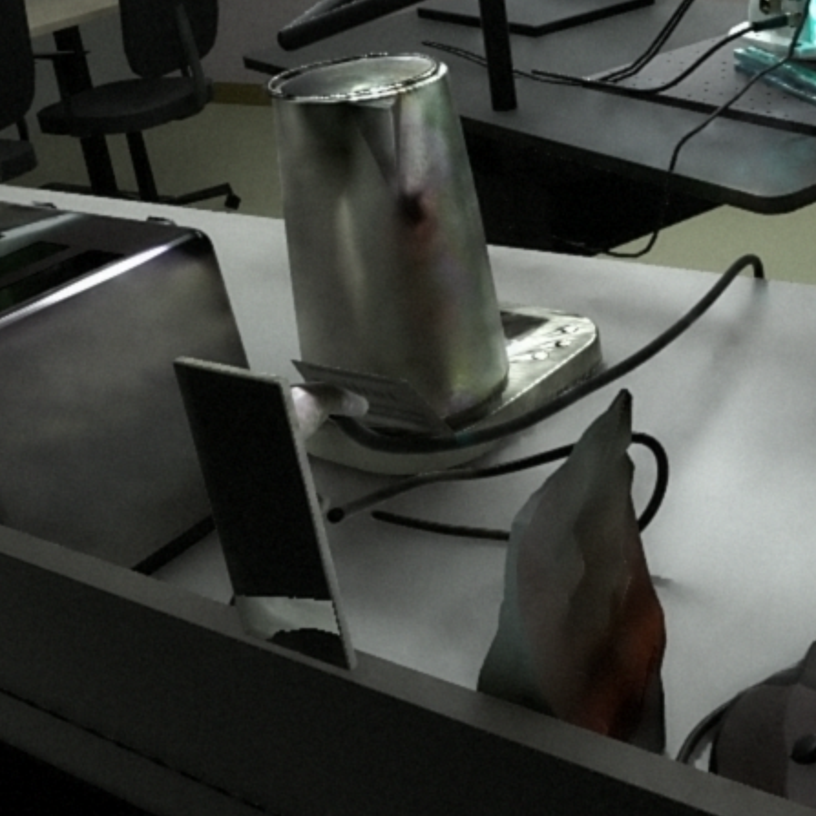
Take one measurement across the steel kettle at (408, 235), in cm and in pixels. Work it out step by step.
Physical size ≈ 12.9 cm
Edges: (288, 259), (481, 222)
Size in the image = √((481 - 288)² + (259 - 222)²) = 197 px
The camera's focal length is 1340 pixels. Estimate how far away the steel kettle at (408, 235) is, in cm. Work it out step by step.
Depth = focal length · physical size / size in the image = 1340 · 12.9 / 197 = 87.7 cm
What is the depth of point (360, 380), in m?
0.644
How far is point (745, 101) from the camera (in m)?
1.511
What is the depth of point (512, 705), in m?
0.512
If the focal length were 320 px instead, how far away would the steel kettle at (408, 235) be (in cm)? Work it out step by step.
Depth = focal length · physical size / size in the image = 320 · 12.9 / 197 = 21.0 cm
